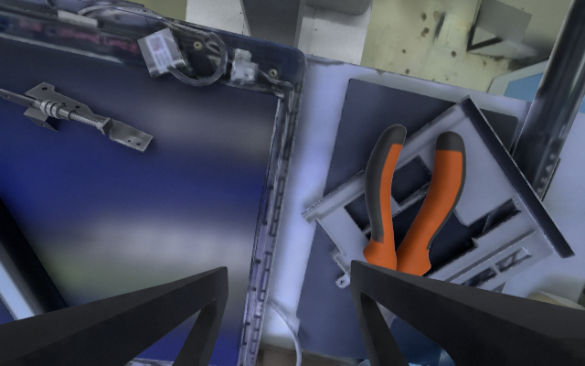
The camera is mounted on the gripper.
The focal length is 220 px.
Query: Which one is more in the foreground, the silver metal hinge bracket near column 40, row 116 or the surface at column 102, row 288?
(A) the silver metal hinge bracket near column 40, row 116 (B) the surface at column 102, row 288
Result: (A) the silver metal hinge bracket near column 40, row 116
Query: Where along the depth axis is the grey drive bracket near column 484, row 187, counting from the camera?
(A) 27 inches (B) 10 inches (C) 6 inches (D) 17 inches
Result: (C) 6 inches
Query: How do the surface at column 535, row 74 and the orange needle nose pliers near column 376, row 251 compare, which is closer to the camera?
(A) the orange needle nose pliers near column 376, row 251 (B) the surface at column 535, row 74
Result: (A) the orange needle nose pliers near column 376, row 251
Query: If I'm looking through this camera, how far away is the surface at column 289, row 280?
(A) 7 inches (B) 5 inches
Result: (A) 7 inches
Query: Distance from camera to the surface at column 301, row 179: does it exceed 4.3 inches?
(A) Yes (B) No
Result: (A) Yes
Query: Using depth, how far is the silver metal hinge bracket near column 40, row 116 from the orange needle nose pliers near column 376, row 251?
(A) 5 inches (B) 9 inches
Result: (B) 9 inches
